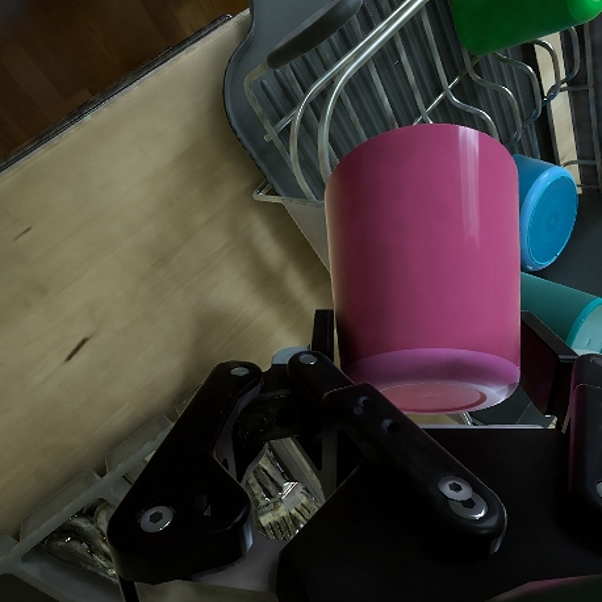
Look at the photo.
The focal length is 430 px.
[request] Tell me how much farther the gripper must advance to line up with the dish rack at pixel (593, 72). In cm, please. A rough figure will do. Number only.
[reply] 31
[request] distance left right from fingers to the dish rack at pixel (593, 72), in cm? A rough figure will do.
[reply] 21 to the right
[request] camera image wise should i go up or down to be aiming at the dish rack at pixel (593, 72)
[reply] up
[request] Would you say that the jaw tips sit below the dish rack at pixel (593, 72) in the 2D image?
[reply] yes
